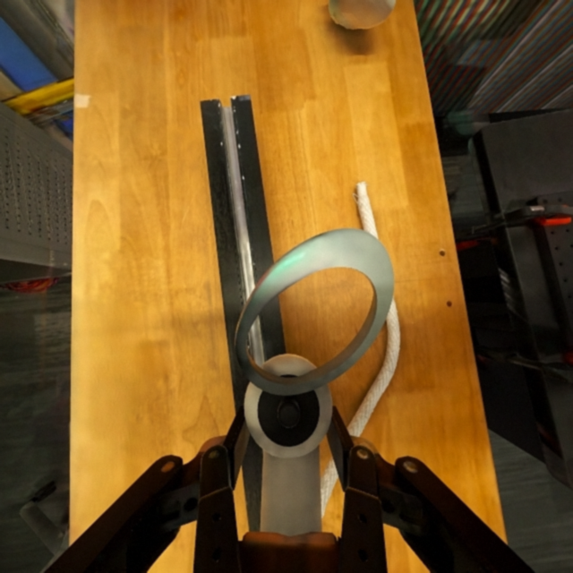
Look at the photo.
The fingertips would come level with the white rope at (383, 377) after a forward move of 12.5 cm.
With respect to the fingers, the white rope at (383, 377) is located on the right.
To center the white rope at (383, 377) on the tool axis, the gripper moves 13.7 cm to the right and 2.7 cm down.
